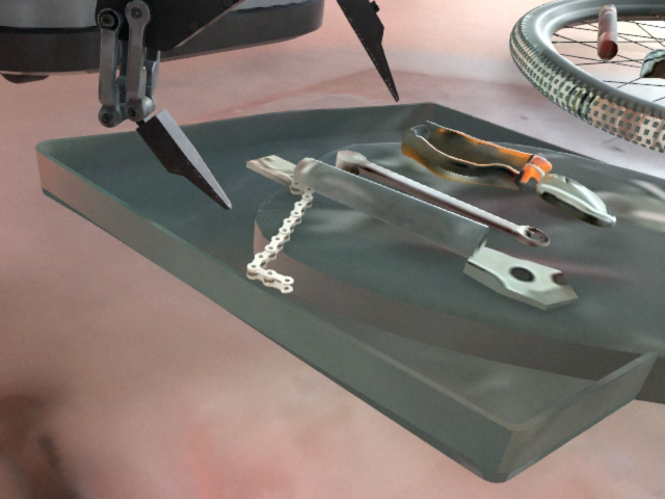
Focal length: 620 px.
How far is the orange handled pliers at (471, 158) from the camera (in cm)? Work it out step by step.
True size: about 18.4 cm
Opposite edges: (402, 137), (600, 199)
Size in pixels = sqrt((600 - 402)^2 + (199 - 137)^2) = 207 px
Distance from the camera = focal length * true size / size in pixels = 620 * 18.4 / 207 = 55.1 cm
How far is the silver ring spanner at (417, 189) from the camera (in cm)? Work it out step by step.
True size: about 19.3 cm
Opposite edges: (336, 156), (549, 242)
Size in pixels = sqrt((549 - 336)^2 + (242 - 156)^2) = 230 px
Distance from the camera = focal length * true size / size in pixels = 620 * 19.3 / 230 = 52.0 cm
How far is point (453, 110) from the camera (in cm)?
73.9
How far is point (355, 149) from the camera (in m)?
0.607
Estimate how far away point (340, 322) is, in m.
0.439
